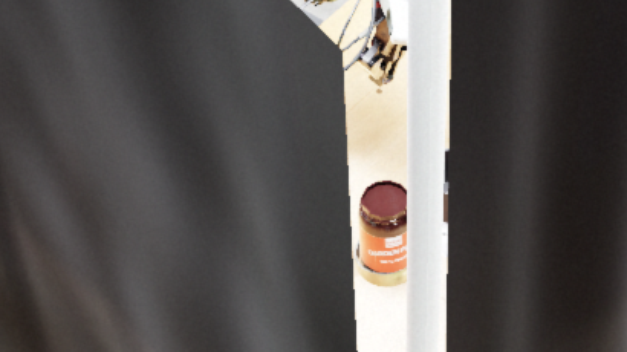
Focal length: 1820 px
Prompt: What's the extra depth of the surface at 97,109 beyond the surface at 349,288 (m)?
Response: 0.24

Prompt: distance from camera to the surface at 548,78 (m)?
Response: 1.26

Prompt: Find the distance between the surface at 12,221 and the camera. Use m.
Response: 1.63

